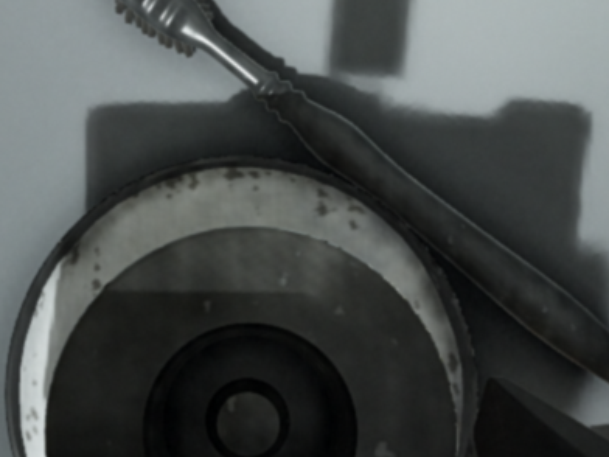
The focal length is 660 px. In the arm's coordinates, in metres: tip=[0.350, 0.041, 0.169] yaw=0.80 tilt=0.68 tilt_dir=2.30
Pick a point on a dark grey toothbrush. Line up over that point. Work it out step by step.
Dark grey toothbrush: at (532, 297)
Going straight down, the gripper lands at: (206, 379)
Error right in the image ≈ 0.087 m
Error up in the image ≈ 0.024 m
Image right, in the arm's axes = (cos(yaw), sin(yaw)) = (cos(0.80), sin(0.80)) = (0.697, 0.717)
Image up, in the arm's axes = (-sin(yaw), cos(yaw)) = (-0.717, 0.697)
Move = error right × image right + error up × image up = 0.087 × (0.697, 0.717) + 0.024 × (-0.717, 0.697) = (0.043, 0.079) m
Goal = tip + move = (0.350, 0.041) + (0.043, 0.079) = (0.393, 0.120) m
Distance to move = √(0.043² + 0.079²) = 0.090 m
Lined up before the move (within 0.02 m)? 0.090 ≥ 0.02, so no
